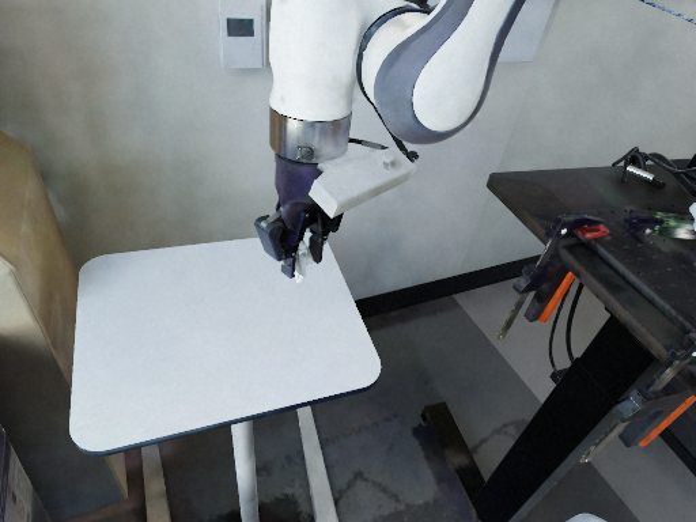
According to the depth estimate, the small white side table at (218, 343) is 63.9 centimetres from the camera.
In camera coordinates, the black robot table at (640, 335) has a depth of 51.1 centimetres.
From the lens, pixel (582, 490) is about 117.7 centimetres away.
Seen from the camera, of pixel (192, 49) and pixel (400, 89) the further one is pixel (192, 49).
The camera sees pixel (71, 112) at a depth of 78.3 centimetres.
